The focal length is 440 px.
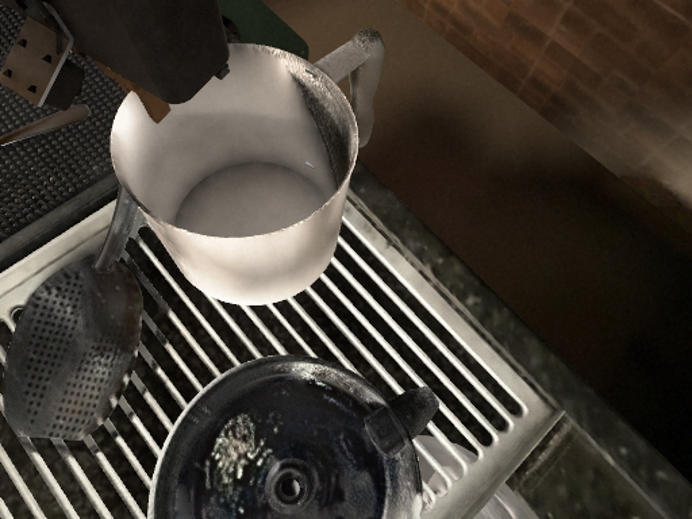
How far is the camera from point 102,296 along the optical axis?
368 mm

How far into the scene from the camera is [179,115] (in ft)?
1.044

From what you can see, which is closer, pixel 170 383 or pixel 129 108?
pixel 129 108

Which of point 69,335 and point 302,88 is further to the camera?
point 69,335

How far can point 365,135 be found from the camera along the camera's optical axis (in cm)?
38.5

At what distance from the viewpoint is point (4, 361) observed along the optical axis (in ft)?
1.153

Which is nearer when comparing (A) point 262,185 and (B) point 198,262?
(B) point 198,262

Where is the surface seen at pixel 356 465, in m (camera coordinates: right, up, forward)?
(0.008, -0.157, 0.337)

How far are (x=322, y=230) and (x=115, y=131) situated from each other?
0.440ft

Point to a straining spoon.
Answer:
(70, 310)

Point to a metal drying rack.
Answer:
[522,434]

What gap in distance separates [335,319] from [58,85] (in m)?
0.251

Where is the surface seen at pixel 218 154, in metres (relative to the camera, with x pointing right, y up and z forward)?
(-0.110, 0.090, 0.382)

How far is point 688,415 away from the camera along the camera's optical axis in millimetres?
1181

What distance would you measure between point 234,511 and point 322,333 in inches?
5.73

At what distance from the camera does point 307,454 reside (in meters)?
0.338

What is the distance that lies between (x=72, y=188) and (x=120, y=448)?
0.782 feet

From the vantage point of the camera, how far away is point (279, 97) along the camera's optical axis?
0.333m

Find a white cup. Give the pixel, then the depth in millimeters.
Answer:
(229,152), 386 millimeters

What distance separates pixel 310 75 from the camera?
0.299 metres
